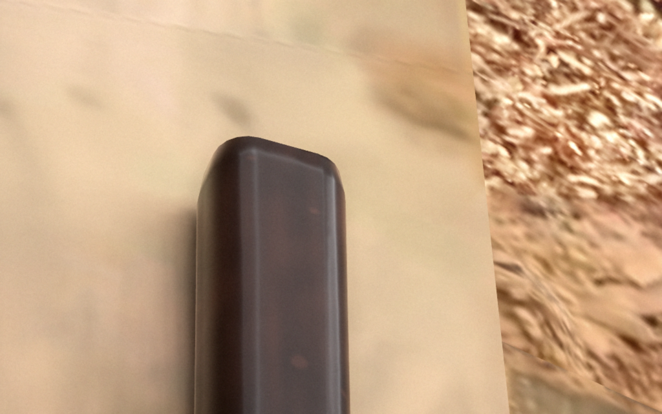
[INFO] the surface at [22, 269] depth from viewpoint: 511 mm
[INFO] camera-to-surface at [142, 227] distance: 535 mm
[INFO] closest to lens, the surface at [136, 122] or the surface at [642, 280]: the surface at [136, 122]
